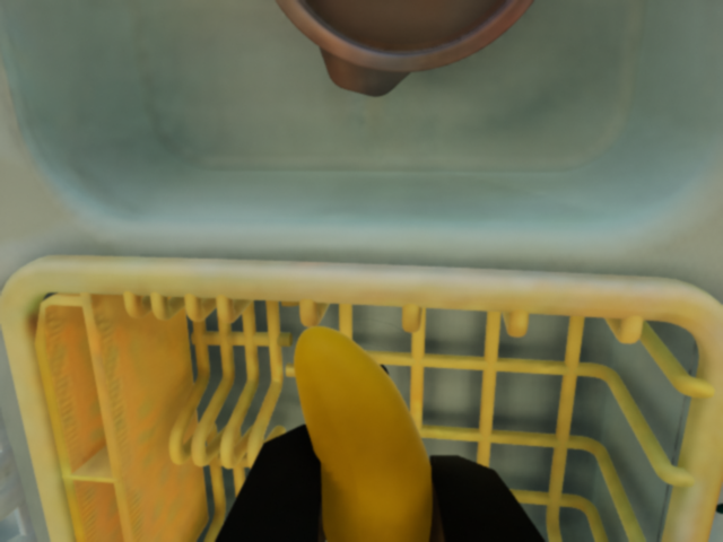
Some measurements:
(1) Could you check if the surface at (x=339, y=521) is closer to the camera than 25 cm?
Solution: yes
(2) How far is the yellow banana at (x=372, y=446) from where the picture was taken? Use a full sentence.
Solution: Measured from the camera, the yellow banana at (x=372, y=446) is 10.1 cm away.
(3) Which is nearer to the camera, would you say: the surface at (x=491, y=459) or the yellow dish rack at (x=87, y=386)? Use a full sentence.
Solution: Between the yellow dish rack at (x=87, y=386) and the surface at (x=491, y=459), the nearer to the camera turns out to be the yellow dish rack at (x=87, y=386).
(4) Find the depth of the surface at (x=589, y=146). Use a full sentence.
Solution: The camera is separated from the surface at (x=589, y=146) by 17.8 cm.
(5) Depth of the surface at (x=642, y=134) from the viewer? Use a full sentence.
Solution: Looking through the camera, the surface at (x=642, y=134) is about 16.0 cm away.
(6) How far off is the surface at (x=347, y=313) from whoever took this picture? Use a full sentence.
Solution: The camera depth at the surface at (x=347, y=313) is 19.3 cm.
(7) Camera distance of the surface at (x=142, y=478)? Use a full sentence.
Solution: The surface at (x=142, y=478) lies at roughly 17.4 cm from the camera.
